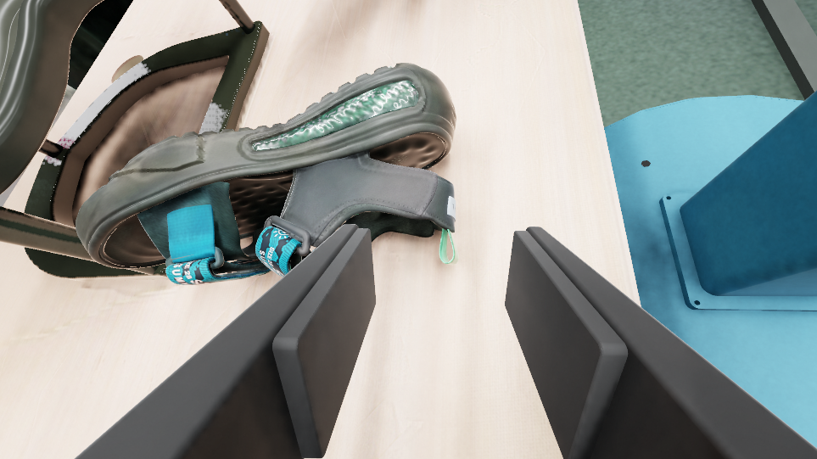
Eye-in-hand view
Before approaching the black sandal near (350, 170), the arm must first move 4.1 centimeters to the left and 1.6 centimeters up.
Depth-wise, along the approach, the black sandal near (350, 170) lies in front of the fingers by 6.7 centimeters.
Only counting the approach direction, the point at (812, 125) is forward of the fingertip plane by 20.0 centimeters.
From the current fingertip position, the point at (365, 347) is reached by moving 3.9 centimeters to the left, 7.7 centimeters down and 5.3 centimeters forward.
Lining my fingers up with the point at (812, 125) takes a sideways move of 31.9 centimeters to the right.
